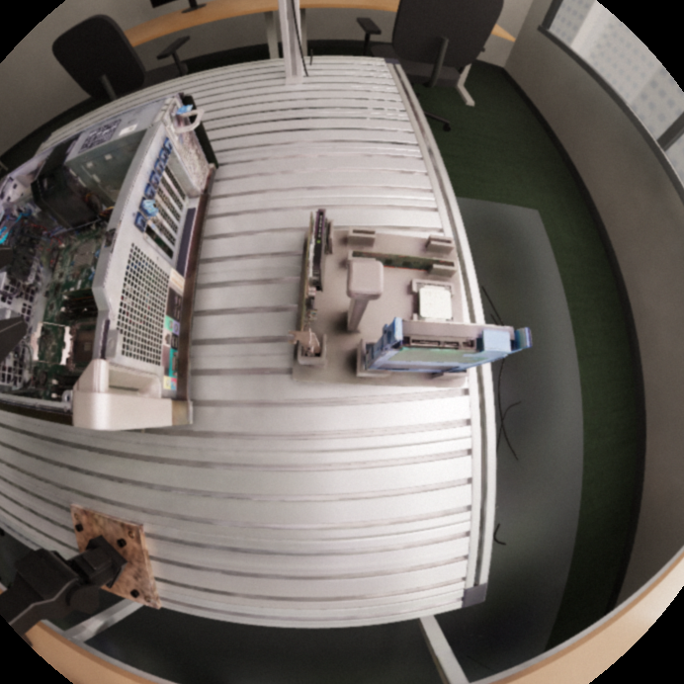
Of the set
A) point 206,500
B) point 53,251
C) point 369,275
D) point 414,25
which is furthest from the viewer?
point 414,25

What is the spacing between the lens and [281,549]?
12.11 inches

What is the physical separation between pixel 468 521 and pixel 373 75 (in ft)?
2.978

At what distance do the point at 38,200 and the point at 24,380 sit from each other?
315 mm

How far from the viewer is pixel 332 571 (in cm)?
30.3

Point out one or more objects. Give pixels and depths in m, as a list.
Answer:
- hard drive (451,343): 0.216 m
- gpu (314,257): 0.299 m
- memory stick (386,259): 0.365 m

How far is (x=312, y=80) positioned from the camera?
0.495m

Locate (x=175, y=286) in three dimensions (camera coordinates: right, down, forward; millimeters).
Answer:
(-209, -70, 328)

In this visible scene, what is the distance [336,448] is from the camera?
0.340 m

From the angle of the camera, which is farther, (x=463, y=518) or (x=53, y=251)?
(x=53, y=251)

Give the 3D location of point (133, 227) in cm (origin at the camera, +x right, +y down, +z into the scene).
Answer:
(-20.5, -11.3, 22.7)

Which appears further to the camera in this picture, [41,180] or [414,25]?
[414,25]

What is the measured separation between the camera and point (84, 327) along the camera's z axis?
327mm

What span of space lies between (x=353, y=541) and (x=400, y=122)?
70.9cm

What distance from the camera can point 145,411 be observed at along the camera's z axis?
9.04 inches

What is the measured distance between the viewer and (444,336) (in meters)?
0.211

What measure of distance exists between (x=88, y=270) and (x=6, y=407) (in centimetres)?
27.6

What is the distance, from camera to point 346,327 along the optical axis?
0.364 m
